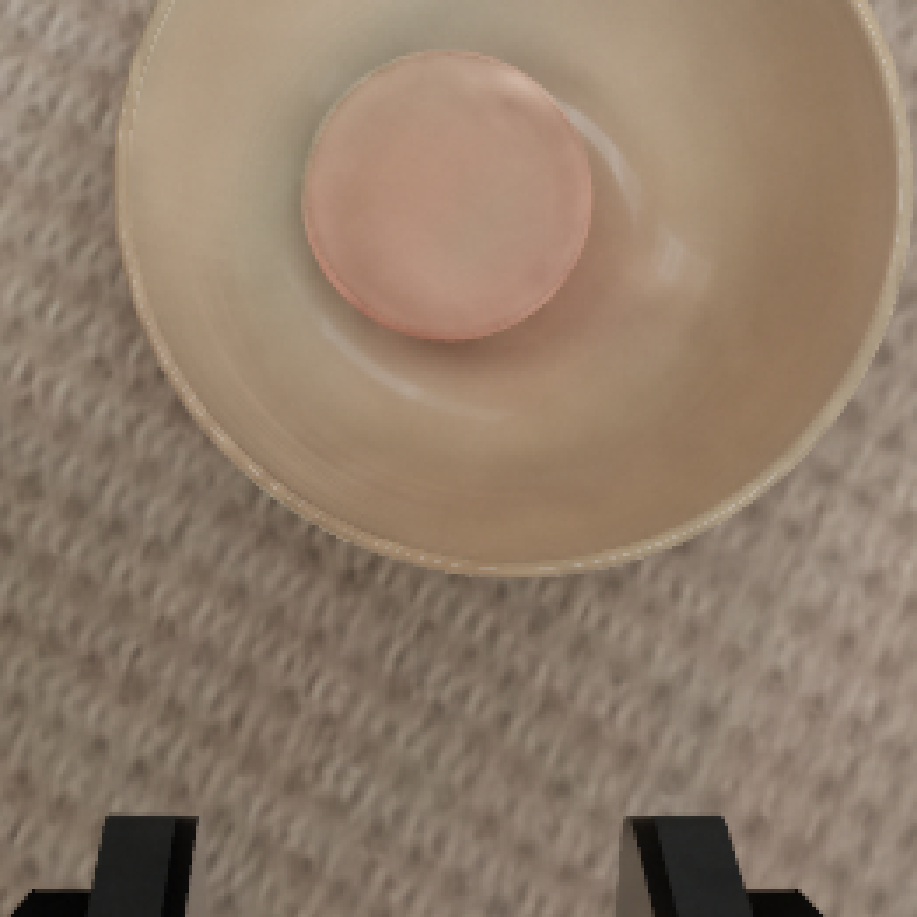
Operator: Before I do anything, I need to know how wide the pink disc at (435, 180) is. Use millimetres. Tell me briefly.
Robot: About 49mm.
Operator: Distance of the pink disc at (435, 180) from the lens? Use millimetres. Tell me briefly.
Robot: 344mm from the camera.
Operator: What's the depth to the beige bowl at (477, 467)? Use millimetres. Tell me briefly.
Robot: Depth: 335mm.
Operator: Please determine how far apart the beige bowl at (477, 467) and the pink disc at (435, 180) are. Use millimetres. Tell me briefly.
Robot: About 49mm apart.
